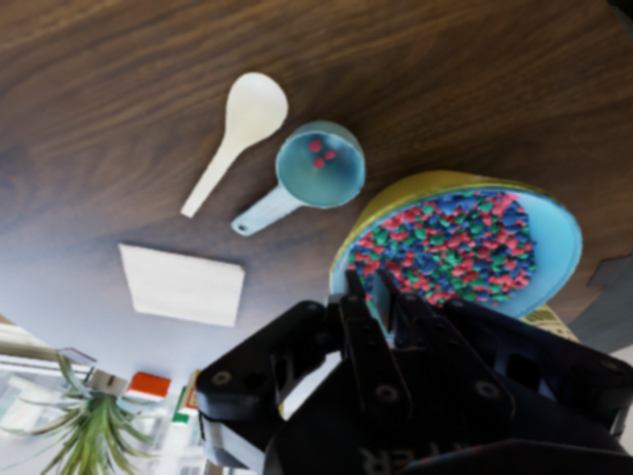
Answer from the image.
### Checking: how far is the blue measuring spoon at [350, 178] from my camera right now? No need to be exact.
about 8 inches

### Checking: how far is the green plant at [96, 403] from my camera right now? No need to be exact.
about 30 inches

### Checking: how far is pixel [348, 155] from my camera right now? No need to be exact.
about 8 inches

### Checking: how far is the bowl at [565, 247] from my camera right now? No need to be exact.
about 7 inches

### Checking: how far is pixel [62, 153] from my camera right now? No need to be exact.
about 9 inches

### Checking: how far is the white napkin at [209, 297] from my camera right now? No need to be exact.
about 13 inches

